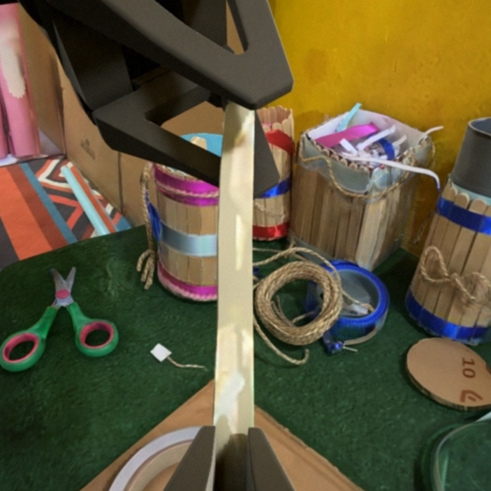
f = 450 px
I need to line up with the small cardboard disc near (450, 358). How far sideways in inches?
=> right by 6.2 inches
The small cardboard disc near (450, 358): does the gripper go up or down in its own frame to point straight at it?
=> down
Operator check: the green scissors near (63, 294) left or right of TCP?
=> left
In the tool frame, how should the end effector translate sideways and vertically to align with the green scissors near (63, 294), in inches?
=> left by 5.9 inches and down by 3.9 inches
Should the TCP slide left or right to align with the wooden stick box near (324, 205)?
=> right
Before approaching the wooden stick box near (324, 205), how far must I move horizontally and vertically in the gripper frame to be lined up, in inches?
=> right by 3.0 inches and down by 1.2 inches
